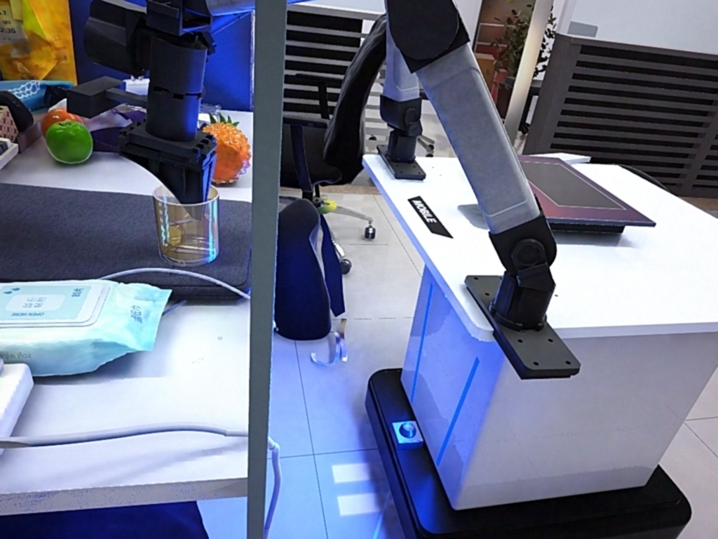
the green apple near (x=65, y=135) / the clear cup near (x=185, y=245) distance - 47.2 centimetres
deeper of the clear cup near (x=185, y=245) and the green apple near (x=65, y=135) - The green apple
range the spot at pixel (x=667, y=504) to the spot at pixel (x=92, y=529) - 119.7 centimetres
